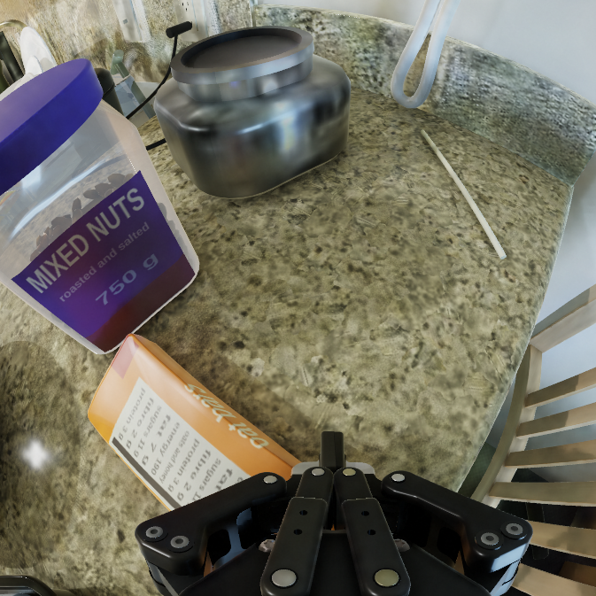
In the approach direction, what's the distance between the fingertips and the chopstick at (491, 234) (inches)? Leave out the unit.
4.4

Lateral shift needed to align the end effector with the chopstick at (491, 234) (inches)? Leave out the unit. Count right as positive.
+5.2

Should the jaws be shifted right to match up with the point at (406, 162)? Yes or no?
yes

Is the point at (327, 113) positioned less than 20 in from the arm's fingertips? Yes or no?
yes

What vertical offset, in the gripper frame, lies between the chopstick at (491, 234) and the gripper's approach axis (inches)? Leave out the unit. Count up as positive.
+4.9

